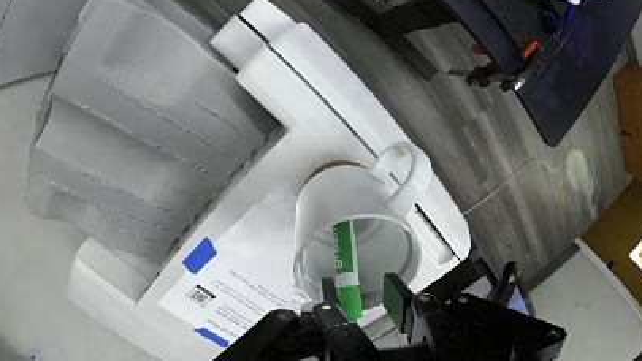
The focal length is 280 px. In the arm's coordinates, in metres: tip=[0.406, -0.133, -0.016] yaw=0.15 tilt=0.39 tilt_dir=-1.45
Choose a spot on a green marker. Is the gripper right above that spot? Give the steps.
Green marker: at (340, 239)
Spot straight below the gripper: (346, 238)
Error right in the picture ≈ -0.005 m
Error up in the picture ≈ -0.001 m
Picture right, in the arm's axes = (cos(yaw), sin(yaw)) = (cos(0.15), sin(0.15)) = (0.989, 0.149)
Picture up, in the arm's axes = (-sin(yaw), cos(yaw)) = (-0.149, 0.989)
Move = error right × picture right + error up × picture up = -0.005 × (0.989, 0.149) + (-0.001) × (-0.149, 0.989) = (-0.005, -0.002) m
Target = tip + move = (0.406, -0.133) + (-0.005, -0.002) = (0.401, -0.135) m
Distance to move = √((-0.005)² + (-0.002)²) = 0.005 m
Lined up (within 0.02 m)? 0.005 < 0.02, so yes
